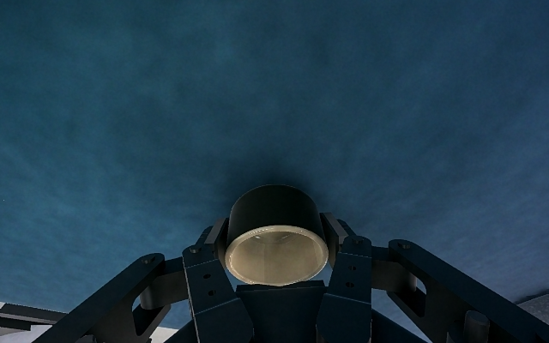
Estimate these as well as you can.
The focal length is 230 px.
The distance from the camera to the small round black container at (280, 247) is 163 mm.
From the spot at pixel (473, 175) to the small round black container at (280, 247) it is 137 mm.
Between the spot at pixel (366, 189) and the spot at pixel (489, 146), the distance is 74 mm.
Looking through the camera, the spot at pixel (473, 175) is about 152 mm away.
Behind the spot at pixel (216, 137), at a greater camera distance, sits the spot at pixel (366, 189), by 28 mm.
